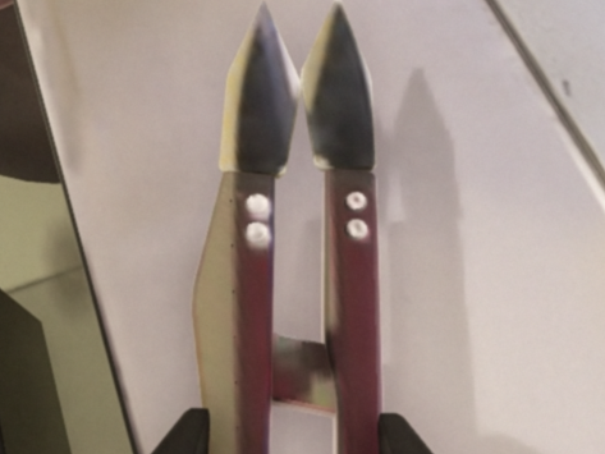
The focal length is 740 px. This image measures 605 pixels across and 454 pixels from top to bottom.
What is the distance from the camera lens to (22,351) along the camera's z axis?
29.83 inches

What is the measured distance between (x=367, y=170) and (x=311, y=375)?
0.116 feet

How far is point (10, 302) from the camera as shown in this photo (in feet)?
2.54

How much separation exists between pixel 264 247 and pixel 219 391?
24 millimetres

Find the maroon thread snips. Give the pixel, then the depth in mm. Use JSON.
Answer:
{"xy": [241, 253], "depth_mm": 116}

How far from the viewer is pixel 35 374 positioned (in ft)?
2.54

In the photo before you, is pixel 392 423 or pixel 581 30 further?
pixel 581 30

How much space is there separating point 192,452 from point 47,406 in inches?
29.98

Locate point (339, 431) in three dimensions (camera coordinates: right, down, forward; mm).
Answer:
(5, 29, 105)

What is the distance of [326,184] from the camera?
0.12 m

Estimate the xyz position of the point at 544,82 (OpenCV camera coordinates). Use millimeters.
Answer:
(51, -31, 161)

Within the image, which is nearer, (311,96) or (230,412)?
(230,412)

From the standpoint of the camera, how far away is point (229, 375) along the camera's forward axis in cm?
10.8

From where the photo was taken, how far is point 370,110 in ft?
0.42

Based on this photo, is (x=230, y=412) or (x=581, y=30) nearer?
(x=230, y=412)

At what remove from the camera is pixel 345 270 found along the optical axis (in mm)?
115

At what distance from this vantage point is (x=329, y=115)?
126mm

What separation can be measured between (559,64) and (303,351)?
0.304ft
